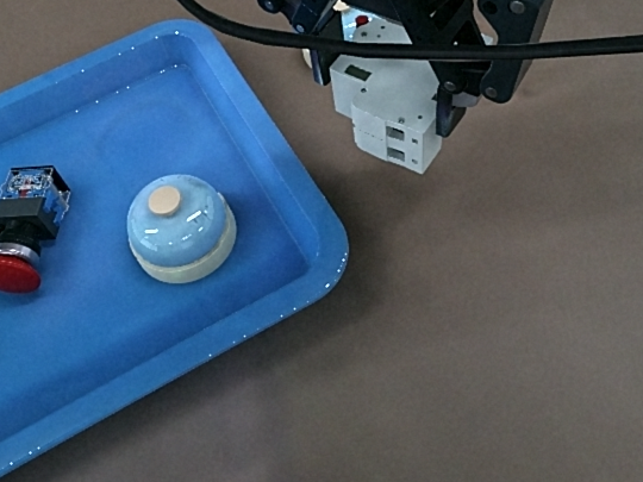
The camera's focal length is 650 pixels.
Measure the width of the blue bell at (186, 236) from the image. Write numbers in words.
Six centimetres
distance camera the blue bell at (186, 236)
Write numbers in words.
Thirty-eight centimetres
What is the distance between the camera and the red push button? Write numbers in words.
Forty-two centimetres
